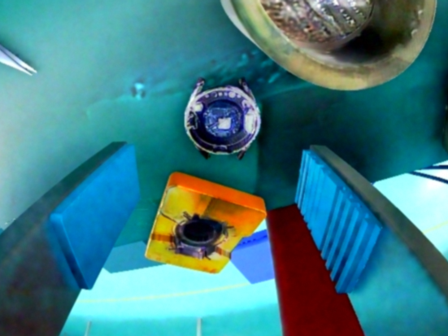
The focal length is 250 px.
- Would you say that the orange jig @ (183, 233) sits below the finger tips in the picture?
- yes
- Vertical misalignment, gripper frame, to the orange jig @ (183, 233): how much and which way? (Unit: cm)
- down by 8.9 centimetres
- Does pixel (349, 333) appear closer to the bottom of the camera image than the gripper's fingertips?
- yes
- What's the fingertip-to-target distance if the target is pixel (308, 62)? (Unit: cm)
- about 5.4 centimetres
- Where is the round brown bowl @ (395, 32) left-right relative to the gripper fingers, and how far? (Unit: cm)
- right by 8.0 centimetres
